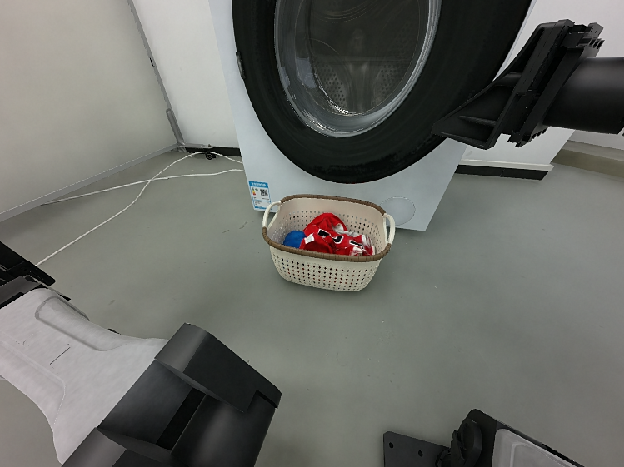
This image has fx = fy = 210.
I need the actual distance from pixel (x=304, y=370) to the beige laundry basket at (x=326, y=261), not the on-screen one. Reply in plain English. In the real scene, pixel (x=304, y=370) and the beige laundry basket at (x=326, y=261) are separated by 208 mm, point to point.
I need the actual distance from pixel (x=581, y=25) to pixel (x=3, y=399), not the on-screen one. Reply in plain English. In the real scene, pixel (x=581, y=25) and pixel (x=3, y=399) are separated by 900 mm, point to point.
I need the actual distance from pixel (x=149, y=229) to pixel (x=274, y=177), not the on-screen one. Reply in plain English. In the real scene, pixel (x=149, y=229) and pixel (x=274, y=177) are separated by 477 mm, point to point.
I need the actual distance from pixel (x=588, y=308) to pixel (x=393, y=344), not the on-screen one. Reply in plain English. In the real scene, pixel (x=588, y=308) and pixel (x=393, y=344) are separated by 497 mm, point to point.
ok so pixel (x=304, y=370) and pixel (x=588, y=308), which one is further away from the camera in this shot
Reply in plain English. Depth comparison of pixel (x=304, y=370) and pixel (x=588, y=308): the farther is pixel (x=588, y=308).
